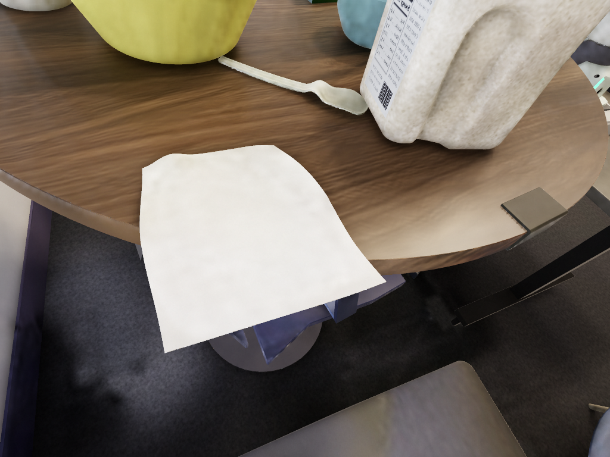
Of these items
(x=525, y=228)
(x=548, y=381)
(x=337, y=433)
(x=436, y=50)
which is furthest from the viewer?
(x=548, y=381)

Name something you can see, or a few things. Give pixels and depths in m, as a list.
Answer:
- white paper (283, 250): 0.182 m
- white spoon (332, 97): 0.284 m

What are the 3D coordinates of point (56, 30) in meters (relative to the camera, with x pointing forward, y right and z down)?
(0.278, -0.218, -0.175)

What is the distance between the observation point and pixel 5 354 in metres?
0.89

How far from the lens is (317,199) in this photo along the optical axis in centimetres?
20.5

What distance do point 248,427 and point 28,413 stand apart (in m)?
0.65

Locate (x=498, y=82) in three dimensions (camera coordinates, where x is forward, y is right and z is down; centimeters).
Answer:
(21.9, 13.4, -10.1)

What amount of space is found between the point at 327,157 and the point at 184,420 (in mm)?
1103

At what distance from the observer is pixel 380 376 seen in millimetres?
1196

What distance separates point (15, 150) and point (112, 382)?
3.650ft

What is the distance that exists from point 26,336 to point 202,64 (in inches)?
45.96

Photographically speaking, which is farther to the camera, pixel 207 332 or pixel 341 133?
pixel 341 133

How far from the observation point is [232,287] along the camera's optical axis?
6.56 inches

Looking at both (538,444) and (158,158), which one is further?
(538,444)

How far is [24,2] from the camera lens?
0.28 m

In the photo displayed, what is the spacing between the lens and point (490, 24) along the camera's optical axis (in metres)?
0.20

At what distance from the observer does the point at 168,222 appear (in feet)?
0.59

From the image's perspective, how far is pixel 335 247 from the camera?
0.618ft
